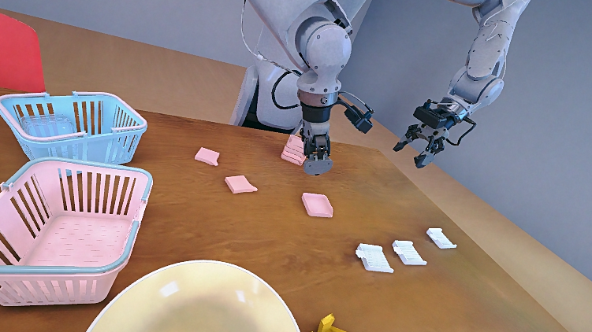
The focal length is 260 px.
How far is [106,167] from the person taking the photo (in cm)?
34.1

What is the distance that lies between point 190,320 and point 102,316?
10.3 cm

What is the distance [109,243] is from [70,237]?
4.4 cm

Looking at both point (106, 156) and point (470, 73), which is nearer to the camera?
point (106, 156)

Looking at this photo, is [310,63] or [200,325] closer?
[200,325]

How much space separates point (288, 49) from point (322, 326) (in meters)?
0.399

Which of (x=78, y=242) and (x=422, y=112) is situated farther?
(x=422, y=112)

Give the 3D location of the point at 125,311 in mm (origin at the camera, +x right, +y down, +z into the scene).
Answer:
(-123, 105, 191)

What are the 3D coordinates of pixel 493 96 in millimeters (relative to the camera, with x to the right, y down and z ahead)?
(484, -172, 643)

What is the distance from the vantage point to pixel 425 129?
0.703 metres

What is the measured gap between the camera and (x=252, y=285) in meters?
0.254

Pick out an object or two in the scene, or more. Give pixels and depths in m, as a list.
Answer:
- white tray (370, 261): 0.495 m
- blue basket (102, 142): 0.406 m
- pink slab (211, 159): 0.569 m
- pink basket (85, 260): 0.317 m

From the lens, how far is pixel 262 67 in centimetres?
75.4

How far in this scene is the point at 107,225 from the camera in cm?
36.4

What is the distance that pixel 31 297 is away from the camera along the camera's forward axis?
0.833ft

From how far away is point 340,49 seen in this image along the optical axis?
40.1 centimetres

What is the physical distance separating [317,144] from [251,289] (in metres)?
0.308

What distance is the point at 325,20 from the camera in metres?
0.420
